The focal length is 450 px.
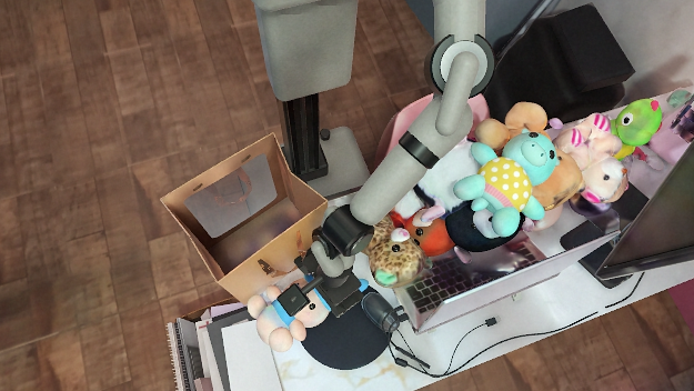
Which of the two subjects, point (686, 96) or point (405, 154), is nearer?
point (405, 154)

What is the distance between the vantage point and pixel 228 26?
2157mm

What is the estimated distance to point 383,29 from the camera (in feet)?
7.22

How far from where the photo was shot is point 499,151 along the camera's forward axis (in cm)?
91.9

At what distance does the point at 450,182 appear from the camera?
0.83m

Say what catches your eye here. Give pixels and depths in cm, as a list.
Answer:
- brown paper gift bag [228, 197]: 84.1 cm
- turquoise plush toy [490, 191]: 74.8 cm

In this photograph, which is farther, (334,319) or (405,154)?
(334,319)

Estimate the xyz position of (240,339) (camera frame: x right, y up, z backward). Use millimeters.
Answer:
(-327, -443, -1369)

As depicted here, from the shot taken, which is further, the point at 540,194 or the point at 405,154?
the point at 540,194

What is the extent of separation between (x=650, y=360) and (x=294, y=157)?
156.5cm

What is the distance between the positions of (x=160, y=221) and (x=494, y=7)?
5.506 ft

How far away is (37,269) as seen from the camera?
1.70 m

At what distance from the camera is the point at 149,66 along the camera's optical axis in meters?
2.05

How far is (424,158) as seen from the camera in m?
0.62

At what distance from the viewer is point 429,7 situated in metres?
2.18

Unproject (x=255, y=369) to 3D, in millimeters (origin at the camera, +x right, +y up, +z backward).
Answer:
(-274, -525, -1339)

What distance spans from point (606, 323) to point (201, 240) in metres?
1.60

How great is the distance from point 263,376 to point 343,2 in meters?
1.07
